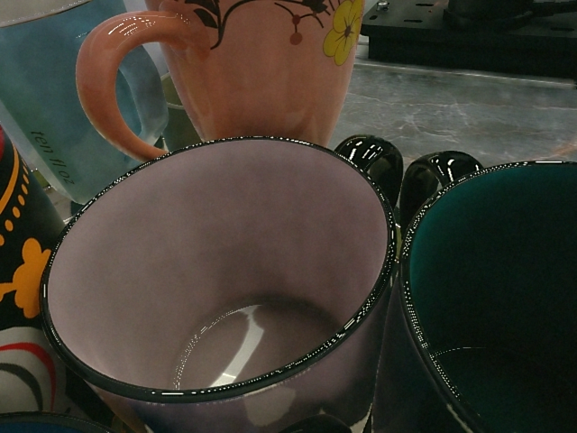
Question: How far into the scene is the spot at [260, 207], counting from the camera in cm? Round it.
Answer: 16 centimeters

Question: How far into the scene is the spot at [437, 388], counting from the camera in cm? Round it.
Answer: 7 centimeters

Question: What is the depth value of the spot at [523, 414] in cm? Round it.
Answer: 14 centimeters

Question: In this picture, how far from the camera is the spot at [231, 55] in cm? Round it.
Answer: 14 centimeters

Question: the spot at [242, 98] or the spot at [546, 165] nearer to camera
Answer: the spot at [546, 165]

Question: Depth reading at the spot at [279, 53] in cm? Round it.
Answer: 14 centimeters

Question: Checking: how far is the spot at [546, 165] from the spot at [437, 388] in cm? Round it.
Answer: 7 centimeters

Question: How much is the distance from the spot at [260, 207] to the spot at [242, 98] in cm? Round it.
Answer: 4 centimeters

